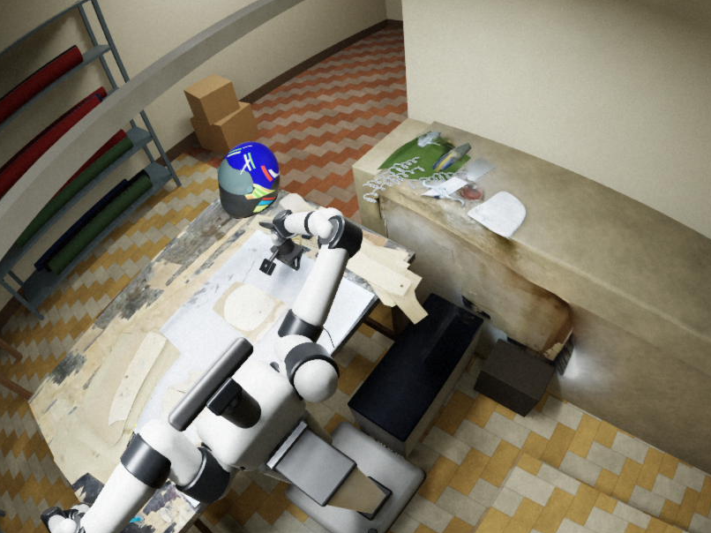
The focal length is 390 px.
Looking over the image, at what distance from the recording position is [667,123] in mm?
976

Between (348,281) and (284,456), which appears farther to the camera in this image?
(348,281)

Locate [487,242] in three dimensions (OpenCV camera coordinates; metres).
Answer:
(0.466, -0.086, 1.327)

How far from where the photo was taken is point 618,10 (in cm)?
83.6

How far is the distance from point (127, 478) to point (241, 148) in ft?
3.998

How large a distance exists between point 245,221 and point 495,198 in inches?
39.07

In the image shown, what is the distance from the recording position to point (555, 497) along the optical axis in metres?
1.414

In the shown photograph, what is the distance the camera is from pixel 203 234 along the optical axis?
156.9 centimetres

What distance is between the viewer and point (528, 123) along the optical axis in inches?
54.51

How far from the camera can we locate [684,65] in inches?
31.44

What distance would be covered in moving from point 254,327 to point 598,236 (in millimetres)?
1224

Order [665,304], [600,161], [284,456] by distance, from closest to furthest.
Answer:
1. [284,456]
2. [665,304]
3. [600,161]

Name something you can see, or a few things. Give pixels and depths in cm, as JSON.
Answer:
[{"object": "low box", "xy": [512, 369], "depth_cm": 167.4}, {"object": "green cloth", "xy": [401, 153], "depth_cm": 156.4}, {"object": "colorful helmet", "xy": [256, 169], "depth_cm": 142.8}, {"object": "folded white cloth", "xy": [512, 212], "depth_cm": 129.2}]

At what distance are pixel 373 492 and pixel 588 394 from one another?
1.210 m

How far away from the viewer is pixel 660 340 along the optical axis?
3.393 feet

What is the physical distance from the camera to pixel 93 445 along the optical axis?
1.027 meters

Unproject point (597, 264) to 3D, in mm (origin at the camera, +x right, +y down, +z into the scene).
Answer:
(797, -7, 1119)

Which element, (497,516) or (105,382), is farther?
(497,516)
